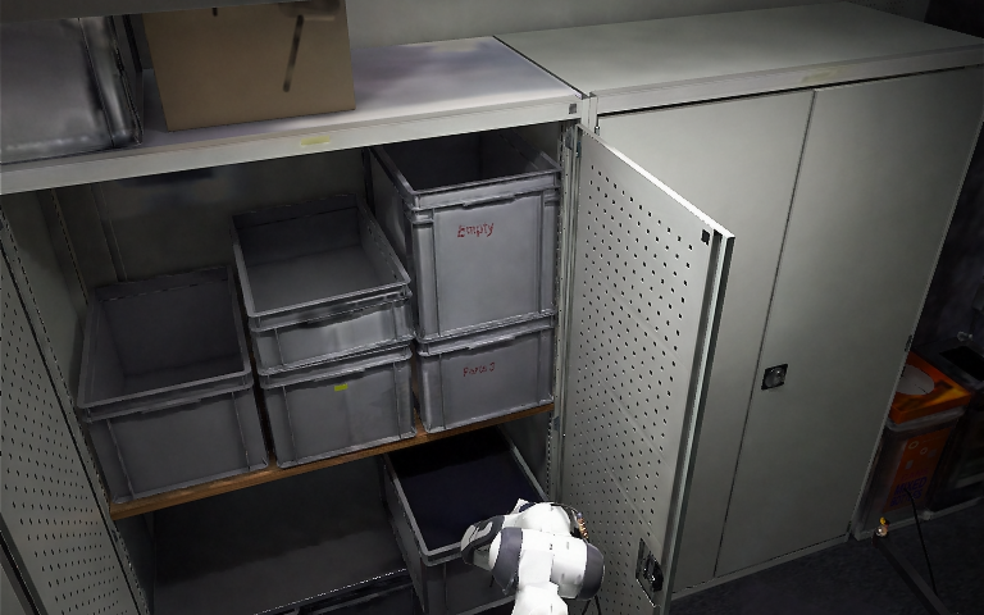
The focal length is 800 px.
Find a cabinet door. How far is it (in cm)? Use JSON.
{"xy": [632, 513], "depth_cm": 196.5}
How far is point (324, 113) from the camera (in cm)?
178.7
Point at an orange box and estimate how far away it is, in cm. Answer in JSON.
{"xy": [902, 408], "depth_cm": 296.1}
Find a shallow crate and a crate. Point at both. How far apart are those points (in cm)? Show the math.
Shallow crate: pixel (340, 287), depth ≈ 231.4 cm
Crate: pixel (163, 433), depth ≈ 198.7 cm
Gap across the image ≈ 52.8 cm
Depth gap = 231.4 - 198.7 = 32.7 cm
Total distance = √(gap across the image² + depth gap²) = √(52.8² + 32.7²) = 62.1 cm
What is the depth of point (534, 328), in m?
2.198
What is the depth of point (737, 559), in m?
3.076
